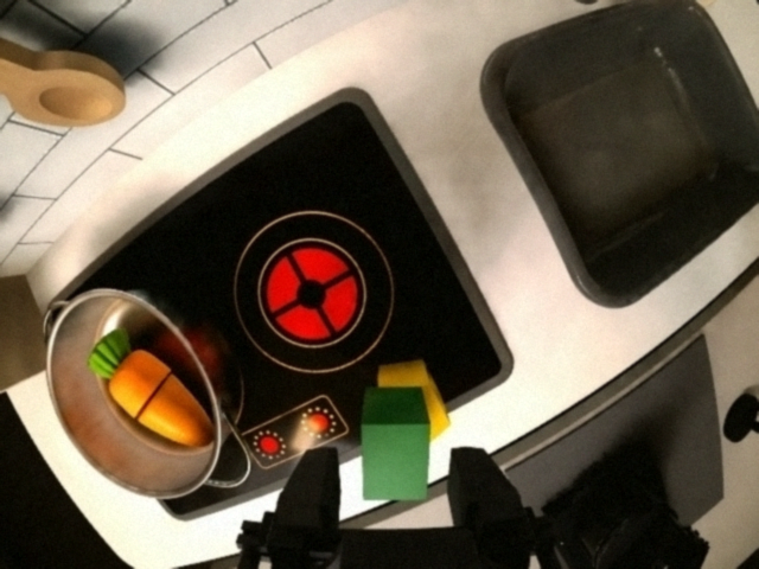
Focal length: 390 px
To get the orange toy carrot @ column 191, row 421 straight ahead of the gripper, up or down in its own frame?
Down.

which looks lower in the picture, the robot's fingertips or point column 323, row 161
The robot's fingertips.

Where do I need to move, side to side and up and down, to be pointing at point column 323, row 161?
3.6 centimeters to the left and 11.5 centimeters up.

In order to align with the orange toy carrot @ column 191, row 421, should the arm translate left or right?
Left.

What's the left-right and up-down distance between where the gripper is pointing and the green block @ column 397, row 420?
0.1 centimeters to the right and 1.7 centimeters up.

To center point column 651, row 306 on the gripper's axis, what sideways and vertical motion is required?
17.4 centimeters to the right and 3.3 centimeters up.

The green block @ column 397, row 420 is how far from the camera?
About 14.4 centimeters.

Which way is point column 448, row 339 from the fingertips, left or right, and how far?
3.3 centimeters to the right.

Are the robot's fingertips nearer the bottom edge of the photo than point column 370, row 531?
No.

